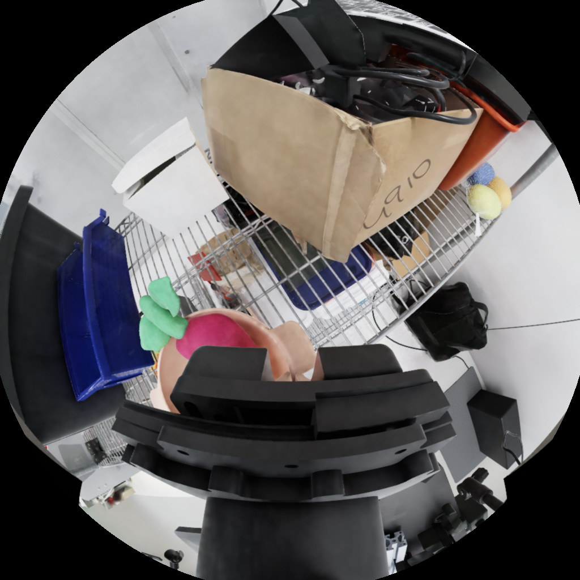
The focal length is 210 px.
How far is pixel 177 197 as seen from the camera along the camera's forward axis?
0.276 meters

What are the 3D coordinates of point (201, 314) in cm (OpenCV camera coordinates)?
(-7.1, 2.0, 15.7)

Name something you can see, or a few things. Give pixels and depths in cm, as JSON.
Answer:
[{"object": "brown cardboard box", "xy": [294, 143], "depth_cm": 16.0}, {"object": "white cardboard box", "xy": [170, 186], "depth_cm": 25.1}, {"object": "blue plastic bin", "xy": [92, 330], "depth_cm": 18.8}, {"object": "black equipment", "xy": [294, 56], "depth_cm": 8.6}, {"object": "magenta plush beet", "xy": [190, 333], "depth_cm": 13.6}]

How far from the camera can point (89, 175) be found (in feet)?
1.711

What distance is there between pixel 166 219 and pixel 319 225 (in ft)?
0.852

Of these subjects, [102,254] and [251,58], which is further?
[102,254]

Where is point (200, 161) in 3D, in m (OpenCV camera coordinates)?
(-0.132, -0.190, 0.247)

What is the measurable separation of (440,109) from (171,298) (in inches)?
12.00

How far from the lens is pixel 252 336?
0.623 ft

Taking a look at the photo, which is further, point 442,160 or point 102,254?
point 102,254

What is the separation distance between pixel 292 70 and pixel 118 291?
0.411 meters

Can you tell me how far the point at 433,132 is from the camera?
118 mm

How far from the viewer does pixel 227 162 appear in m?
0.304

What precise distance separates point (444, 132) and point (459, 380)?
1.245 metres

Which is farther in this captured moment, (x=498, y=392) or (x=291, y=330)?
(x=498, y=392)

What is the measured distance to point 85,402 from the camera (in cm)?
19.4

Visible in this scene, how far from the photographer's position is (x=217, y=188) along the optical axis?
314 mm

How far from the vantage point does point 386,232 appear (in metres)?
0.641
